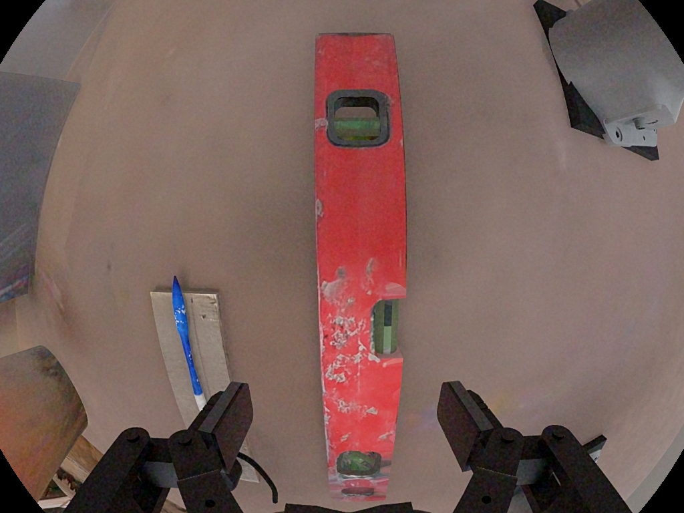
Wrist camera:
Along the viewing direction, how far away is the red spirit level at <363, 419>?
(a) 3.8in
(b) 7.5in
b

So how far away from us is the point at <325, 268> in this picture?
(a) 6.9in
(b) 20.5in
(c) 11.9in
a

The point at <336, 120> — depth?
(a) 6.7in
(b) 4.6in
(c) 3.2in
(d) 9.6in
a

